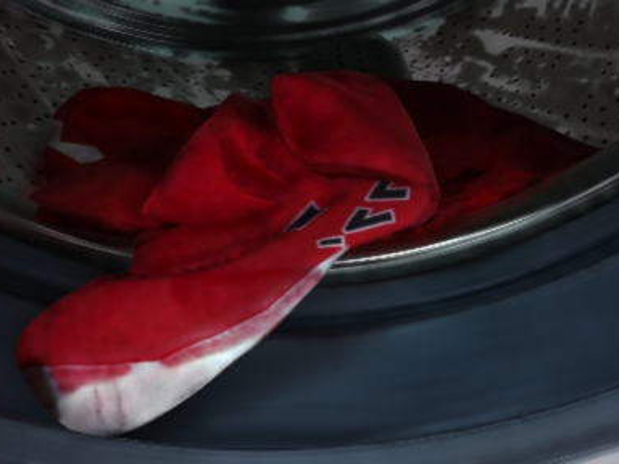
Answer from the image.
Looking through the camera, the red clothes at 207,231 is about 25.1 cm away.
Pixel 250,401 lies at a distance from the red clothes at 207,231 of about 5.5 cm.
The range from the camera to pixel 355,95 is 27.1 cm.
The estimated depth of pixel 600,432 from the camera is 24.4 cm.
